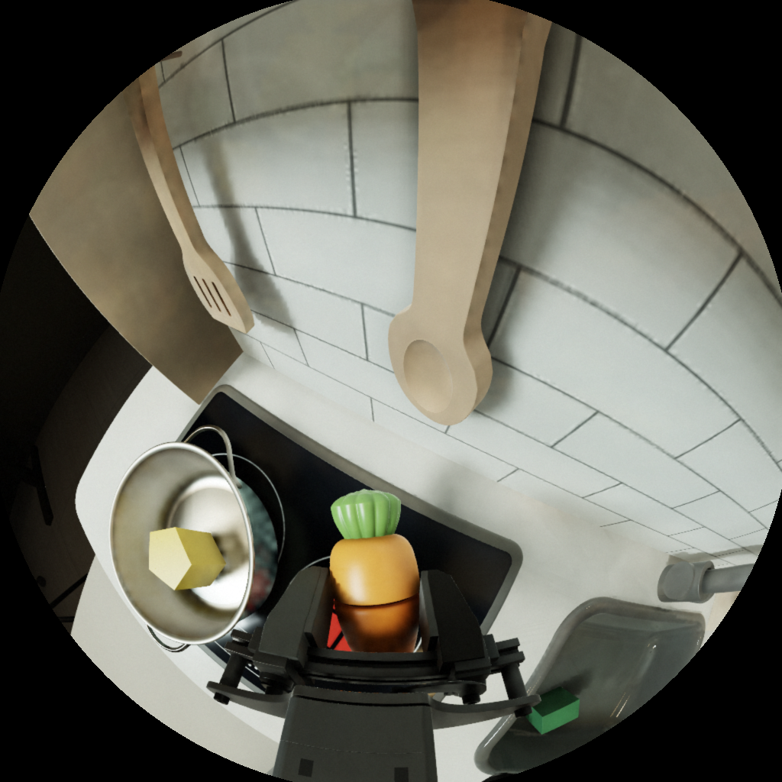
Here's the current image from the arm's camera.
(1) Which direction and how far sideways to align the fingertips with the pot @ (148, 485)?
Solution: 16.6 cm left
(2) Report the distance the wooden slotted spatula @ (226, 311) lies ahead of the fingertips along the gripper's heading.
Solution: 4.6 cm
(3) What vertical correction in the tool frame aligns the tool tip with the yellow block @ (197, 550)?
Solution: 1.8 cm down
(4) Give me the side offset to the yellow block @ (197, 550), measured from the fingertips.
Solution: 11.1 cm left
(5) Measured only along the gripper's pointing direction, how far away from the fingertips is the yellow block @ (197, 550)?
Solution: 1.9 cm
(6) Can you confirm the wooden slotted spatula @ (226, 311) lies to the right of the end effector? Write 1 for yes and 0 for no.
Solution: 0
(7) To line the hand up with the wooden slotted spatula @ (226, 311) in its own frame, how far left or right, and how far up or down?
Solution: 7.7 cm left and 11.6 cm up
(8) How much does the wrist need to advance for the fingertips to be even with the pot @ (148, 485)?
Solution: 4.0 cm
